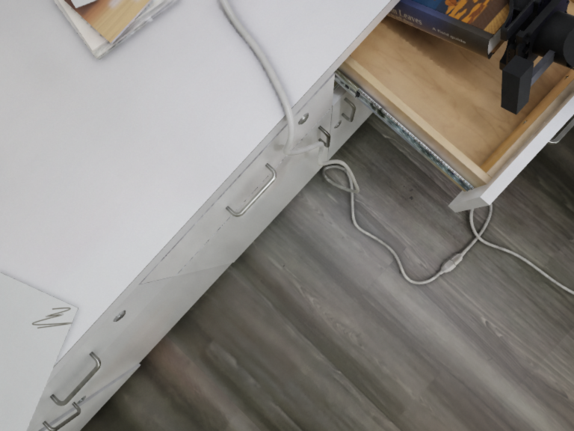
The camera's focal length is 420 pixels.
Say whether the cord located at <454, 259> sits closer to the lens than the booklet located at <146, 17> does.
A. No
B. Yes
A
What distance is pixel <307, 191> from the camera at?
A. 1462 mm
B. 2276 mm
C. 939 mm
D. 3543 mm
A
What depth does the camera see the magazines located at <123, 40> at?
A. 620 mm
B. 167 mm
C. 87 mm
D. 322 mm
A
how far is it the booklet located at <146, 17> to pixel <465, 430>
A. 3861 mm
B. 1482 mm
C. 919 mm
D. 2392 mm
B
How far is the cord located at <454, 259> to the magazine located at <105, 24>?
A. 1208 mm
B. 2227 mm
A
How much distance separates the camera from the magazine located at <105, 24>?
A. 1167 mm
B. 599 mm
B
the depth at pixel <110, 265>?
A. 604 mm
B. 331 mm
A
